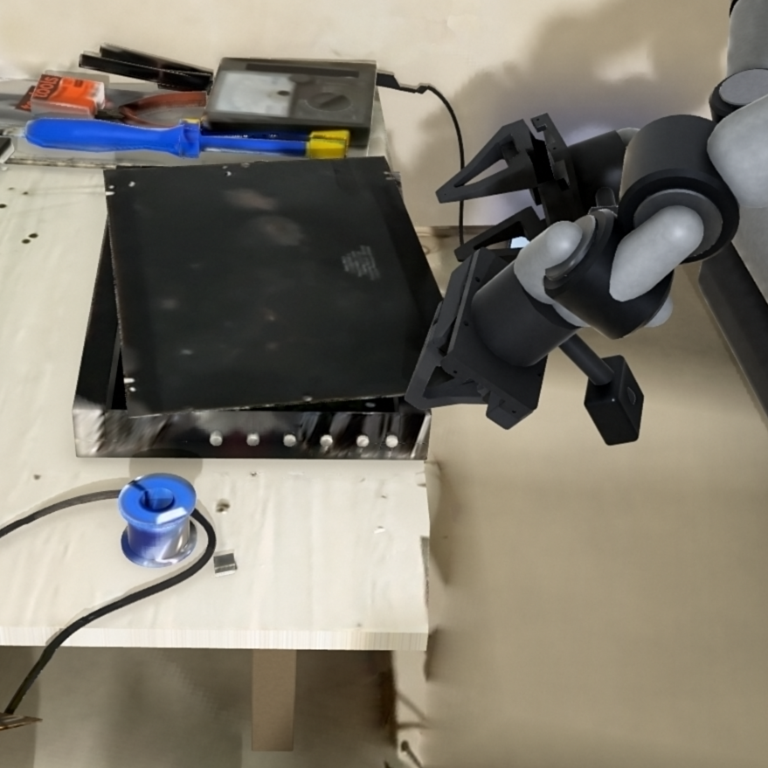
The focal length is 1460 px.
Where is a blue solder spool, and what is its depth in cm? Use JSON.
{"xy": [146, 533], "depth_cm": 91.9}
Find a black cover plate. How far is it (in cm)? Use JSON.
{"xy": [273, 259], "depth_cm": 113.7}
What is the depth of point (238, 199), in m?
1.206
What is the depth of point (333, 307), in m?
1.090
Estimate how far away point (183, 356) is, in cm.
103.2
